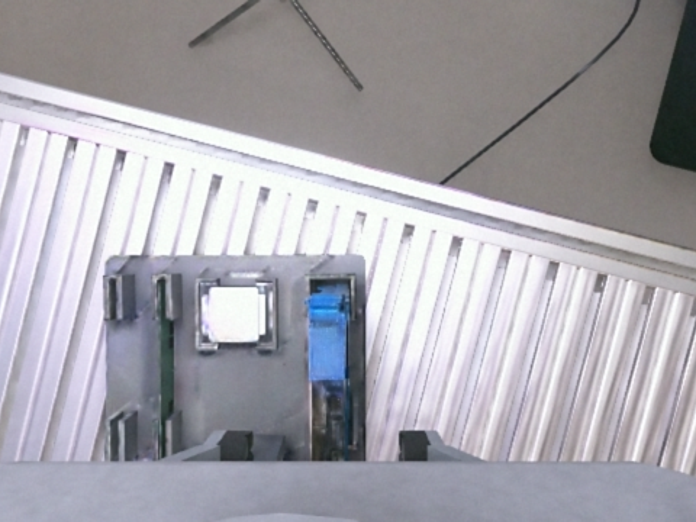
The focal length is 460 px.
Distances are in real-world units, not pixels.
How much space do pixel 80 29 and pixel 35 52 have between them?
0.13m

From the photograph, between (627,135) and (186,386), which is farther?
(627,135)

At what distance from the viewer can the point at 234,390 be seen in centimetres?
36.7

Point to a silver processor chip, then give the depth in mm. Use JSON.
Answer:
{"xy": [222, 318], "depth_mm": 353}

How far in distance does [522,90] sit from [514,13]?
198mm

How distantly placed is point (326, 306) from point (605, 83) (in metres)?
1.27

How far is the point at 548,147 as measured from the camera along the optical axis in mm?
1188

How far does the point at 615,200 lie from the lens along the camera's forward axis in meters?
1.19

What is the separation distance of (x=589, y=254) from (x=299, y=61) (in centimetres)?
101.0

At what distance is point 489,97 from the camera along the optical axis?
1.19 meters

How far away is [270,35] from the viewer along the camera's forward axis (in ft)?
3.88

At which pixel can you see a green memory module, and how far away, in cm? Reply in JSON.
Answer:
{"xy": [168, 358], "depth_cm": 35.6}

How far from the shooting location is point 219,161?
0.37m

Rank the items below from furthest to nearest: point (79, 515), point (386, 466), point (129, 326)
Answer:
point (129, 326) > point (386, 466) > point (79, 515)

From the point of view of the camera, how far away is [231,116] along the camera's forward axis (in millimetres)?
1186

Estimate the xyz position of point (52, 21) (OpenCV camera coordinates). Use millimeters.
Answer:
(-759, -617, 1182)

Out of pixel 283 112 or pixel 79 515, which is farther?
pixel 283 112

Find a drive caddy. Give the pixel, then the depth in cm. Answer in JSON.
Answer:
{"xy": [321, 380], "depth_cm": 22.1}

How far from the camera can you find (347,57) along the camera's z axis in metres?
1.18

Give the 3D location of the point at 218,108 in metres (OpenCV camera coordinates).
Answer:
(-0.335, -0.394, 1.185)
